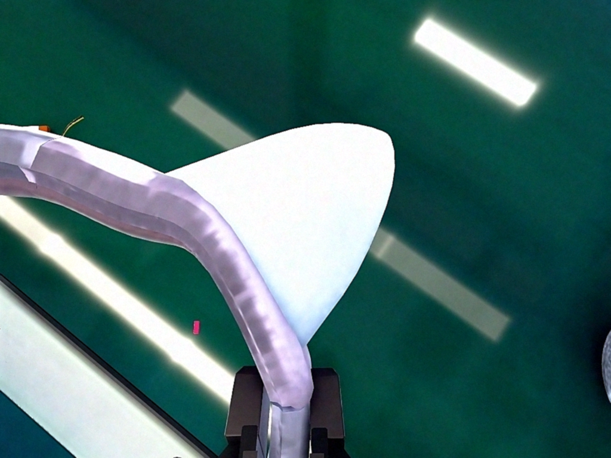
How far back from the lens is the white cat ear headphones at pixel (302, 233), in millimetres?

about 96 millimetres

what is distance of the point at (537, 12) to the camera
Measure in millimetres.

about 259 millimetres

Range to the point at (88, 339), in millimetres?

about 213 millimetres

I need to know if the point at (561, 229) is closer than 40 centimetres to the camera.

yep

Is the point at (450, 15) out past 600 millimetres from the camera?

nope

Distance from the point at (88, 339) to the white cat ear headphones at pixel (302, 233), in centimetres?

about 17.9 centimetres

